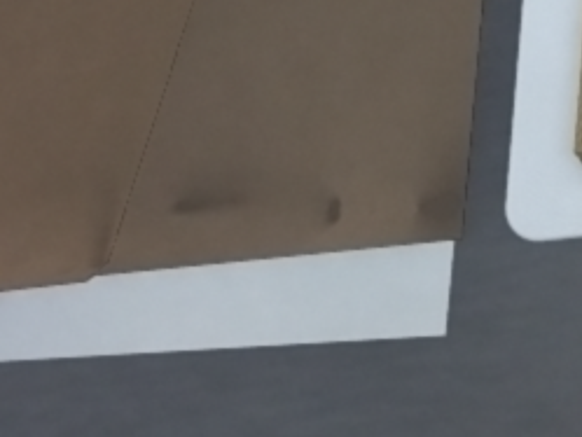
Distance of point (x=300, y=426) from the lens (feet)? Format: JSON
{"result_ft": 9.0}
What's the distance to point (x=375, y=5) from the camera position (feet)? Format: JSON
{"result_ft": 9.8}
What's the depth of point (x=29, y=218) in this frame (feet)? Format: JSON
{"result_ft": 10.2}
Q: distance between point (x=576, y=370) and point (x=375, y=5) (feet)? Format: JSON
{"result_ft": 2.3}
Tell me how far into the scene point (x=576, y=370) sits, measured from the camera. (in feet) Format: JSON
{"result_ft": 8.4}
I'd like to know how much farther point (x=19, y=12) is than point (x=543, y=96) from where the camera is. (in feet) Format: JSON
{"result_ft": 4.9}
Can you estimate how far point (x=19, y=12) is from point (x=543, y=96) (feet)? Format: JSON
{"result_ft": 5.5}
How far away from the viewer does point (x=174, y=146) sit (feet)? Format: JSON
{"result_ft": 10.0}
